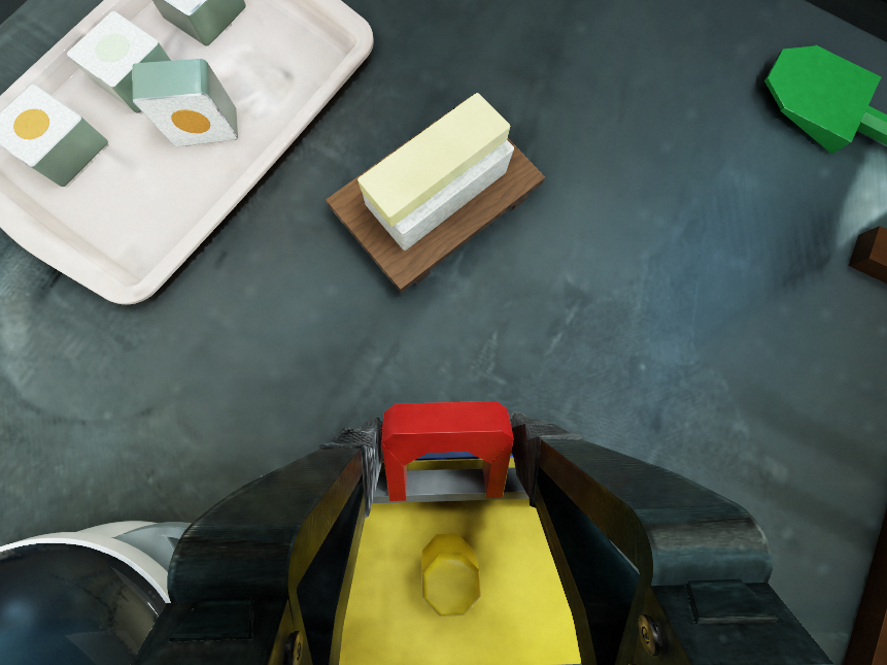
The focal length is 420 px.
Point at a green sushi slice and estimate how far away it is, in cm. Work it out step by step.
Position in the image: (193, 95)
Edge pixels: (181, 59), (187, 145)
Span in the image = sqrt((187 - 181)^2 + (145 - 59)^2) = 86 px
Real span: about 4.4 cm
Depth = focal length * real span / span in the image = 420 * 4.4 / 86 = 21.5 cm
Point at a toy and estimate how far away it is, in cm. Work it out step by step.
Position in the image: (446, 428)
Edge pixels: (383, 453), (511, 449)
Span in the image = sqrt((511 - 383)^2 + (453 - 449)^2) = 128 px
Real span: about 4.0 cm
Depth = focal length * real span / span in the image = 420 * 4.0 / 128 = 13.1 cm
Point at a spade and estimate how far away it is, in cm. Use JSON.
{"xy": [820, 98], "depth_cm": 25.1}
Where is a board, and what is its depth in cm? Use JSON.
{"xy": [355, 215], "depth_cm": 22.9}
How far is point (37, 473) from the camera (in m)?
0.213
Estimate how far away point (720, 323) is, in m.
0.236
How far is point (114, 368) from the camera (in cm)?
22.4
